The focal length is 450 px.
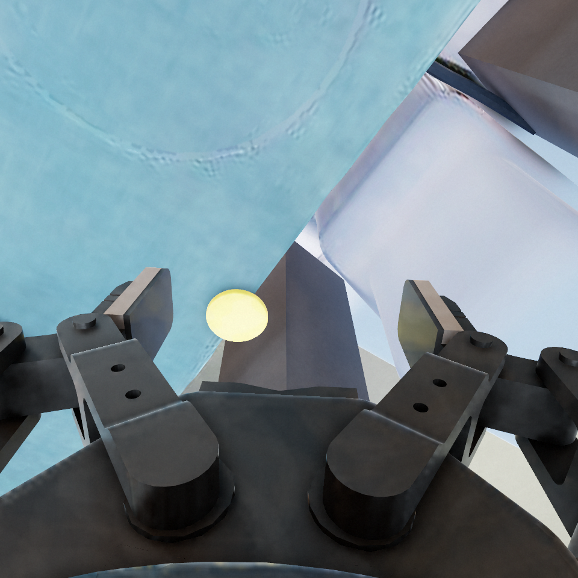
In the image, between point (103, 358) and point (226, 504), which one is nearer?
point (226, 504)

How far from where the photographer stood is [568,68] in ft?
1.282

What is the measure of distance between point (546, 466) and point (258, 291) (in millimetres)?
606

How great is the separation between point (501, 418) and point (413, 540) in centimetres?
5.7

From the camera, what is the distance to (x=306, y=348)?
0.541m

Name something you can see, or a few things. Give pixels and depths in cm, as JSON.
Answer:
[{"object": "yellow disc", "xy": [248, 315], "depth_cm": 35.5}]

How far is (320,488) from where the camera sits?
64 mm

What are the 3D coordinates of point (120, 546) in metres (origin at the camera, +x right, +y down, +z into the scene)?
(-0.021, 0.032, 0.056)

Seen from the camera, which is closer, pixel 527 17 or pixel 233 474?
pixel 233 474

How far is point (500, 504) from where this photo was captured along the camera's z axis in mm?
64

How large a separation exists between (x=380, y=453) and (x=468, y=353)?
4.9cm

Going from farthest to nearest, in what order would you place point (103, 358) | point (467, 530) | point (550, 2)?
point (550, 2) → point (103, 358) → point (467, 530)

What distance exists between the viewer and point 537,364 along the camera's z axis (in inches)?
4.01

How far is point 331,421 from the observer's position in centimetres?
7.9

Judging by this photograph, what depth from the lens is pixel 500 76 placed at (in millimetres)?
525

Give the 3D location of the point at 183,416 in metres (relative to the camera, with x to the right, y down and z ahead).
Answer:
(-0.015, 0.019, 0.066)

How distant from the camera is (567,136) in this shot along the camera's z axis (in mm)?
490

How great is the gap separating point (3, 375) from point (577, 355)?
0.126 meters
